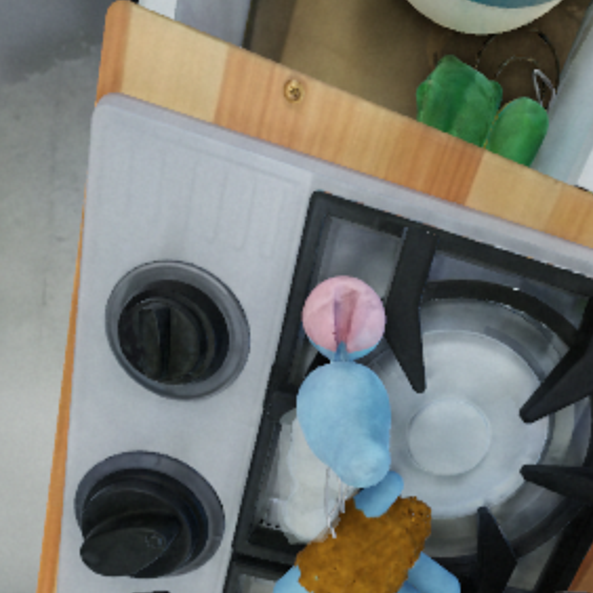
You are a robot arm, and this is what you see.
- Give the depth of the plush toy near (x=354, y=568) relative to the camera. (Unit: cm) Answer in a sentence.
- The distance between the lens and the plush toy near (x=354, y=568) is 12.0 centimetres.
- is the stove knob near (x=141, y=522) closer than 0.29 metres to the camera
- yes
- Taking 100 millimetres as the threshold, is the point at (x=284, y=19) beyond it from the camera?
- yes
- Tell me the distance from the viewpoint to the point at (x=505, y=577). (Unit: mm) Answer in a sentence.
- The point at (x=505, y=577) has a depth from the camera of 135 millimetres.
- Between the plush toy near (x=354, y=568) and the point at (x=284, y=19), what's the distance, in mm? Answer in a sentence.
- The real-world distance between the plush toy near (x=354, y=568) and the point at (x=284, y=19) is approximately 243 millimetres.
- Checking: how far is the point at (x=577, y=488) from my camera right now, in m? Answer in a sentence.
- The z-distance from the camera to the point at (x=577, y=488) is 0.128 metres.
